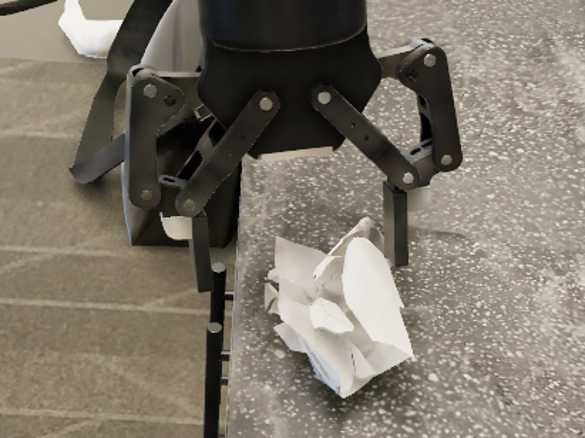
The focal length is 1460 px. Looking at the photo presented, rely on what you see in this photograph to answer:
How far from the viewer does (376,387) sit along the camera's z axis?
0.685m

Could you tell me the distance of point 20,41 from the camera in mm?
2459

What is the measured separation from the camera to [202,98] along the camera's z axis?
63.6 cm

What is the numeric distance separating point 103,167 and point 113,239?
10.8 cm

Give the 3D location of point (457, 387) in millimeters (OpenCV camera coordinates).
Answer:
(78, 80, 688)

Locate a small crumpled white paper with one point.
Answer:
(350, 297)

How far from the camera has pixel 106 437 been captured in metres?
1.793

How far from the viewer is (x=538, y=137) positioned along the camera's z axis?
849mm

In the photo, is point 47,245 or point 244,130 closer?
point 244,130

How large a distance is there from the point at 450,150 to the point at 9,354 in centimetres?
132.1

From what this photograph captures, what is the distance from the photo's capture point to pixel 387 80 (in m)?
0.886

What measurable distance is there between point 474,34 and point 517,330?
27.4 cm

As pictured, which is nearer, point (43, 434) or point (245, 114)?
point (245, 114)

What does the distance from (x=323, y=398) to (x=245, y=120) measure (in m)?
0.138

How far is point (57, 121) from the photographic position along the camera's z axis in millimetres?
2289

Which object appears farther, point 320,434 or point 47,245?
point 47,245

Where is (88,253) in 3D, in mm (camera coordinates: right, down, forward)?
(-285, 49, 2053)

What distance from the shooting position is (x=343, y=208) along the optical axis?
787mm
